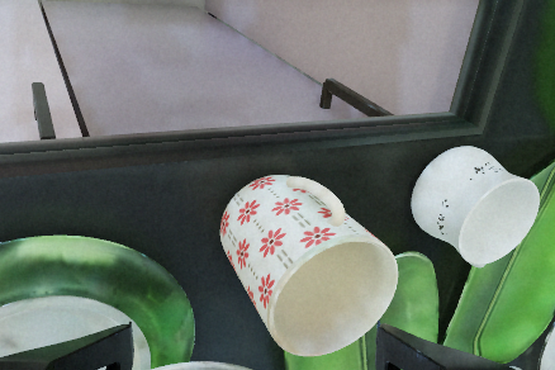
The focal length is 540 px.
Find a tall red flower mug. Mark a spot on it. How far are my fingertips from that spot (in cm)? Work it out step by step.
Where the fingertips would meet: pixel (253, 339), depth ≈ 21.0 cm
Tall red flower mug: pixel (285, 254), depth ≈ 28.7 cm
Ahead = object depth - fingertip depth = 28.7 - 21.0 = 7.7 cm
Right of the fingertips ≈ 1.5 cm
Down from the fingertips ≈ -2.6 cm
Straight-line distance = √(ahead² + right² + down²) = √(7.7² + 1.5² + (-2.6)²) = 8.3 cm
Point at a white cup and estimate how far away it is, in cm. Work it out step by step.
Pixel: (480, 208)
Edges: (425, 168), (523, 238)
Apparent span = √((523 - 425)² + (238 - 168)²) = 120 px
True span ≈ 8.9 cm
Depth = focal length × true span / apparent span = 540 × 8.9 / 120 = 40.0 cm
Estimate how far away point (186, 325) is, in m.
0.37
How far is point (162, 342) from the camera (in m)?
0.38
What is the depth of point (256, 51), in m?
0.81
